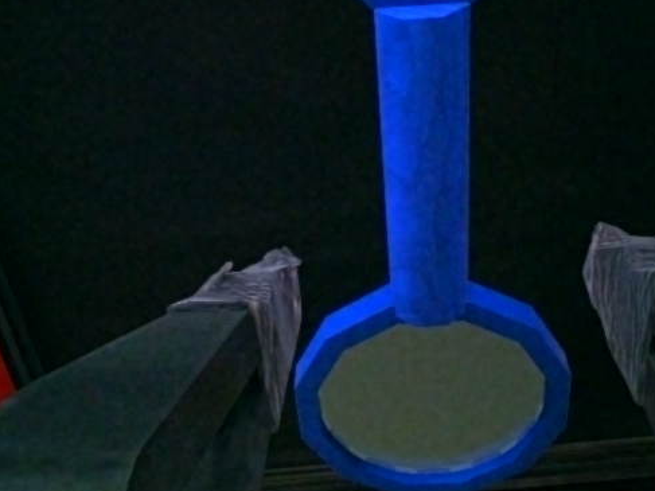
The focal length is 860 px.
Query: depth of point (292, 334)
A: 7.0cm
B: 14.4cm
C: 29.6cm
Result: B
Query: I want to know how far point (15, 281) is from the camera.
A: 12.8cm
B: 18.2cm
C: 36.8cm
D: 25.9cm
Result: C
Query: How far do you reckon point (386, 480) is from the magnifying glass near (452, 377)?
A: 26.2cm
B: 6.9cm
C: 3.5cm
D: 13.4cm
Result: C
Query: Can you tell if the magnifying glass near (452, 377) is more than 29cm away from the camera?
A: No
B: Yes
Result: A
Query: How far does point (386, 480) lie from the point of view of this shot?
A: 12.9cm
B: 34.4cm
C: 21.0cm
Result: C
